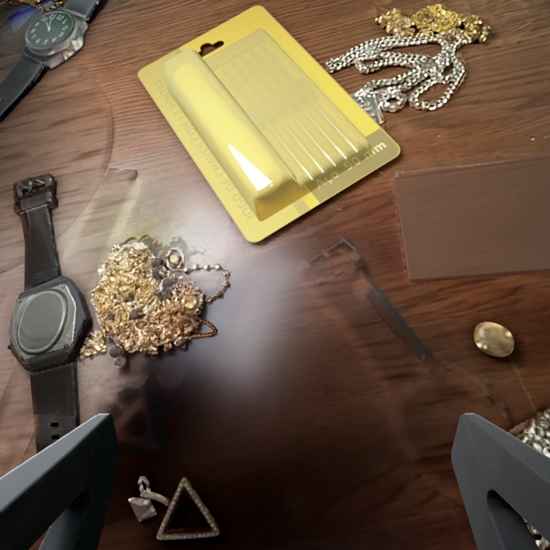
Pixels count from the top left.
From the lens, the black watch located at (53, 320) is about 17 cm away.
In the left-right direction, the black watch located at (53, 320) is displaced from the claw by 10 cm to the left.
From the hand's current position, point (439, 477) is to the right.
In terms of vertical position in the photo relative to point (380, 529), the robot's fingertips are further up.
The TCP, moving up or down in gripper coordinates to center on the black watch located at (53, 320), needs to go 2 cm down.
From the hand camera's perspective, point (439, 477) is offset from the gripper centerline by 5 cm down.
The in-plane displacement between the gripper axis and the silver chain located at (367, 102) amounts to 5 cm to the right and 7 cm up.
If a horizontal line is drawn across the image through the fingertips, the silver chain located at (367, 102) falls above it.
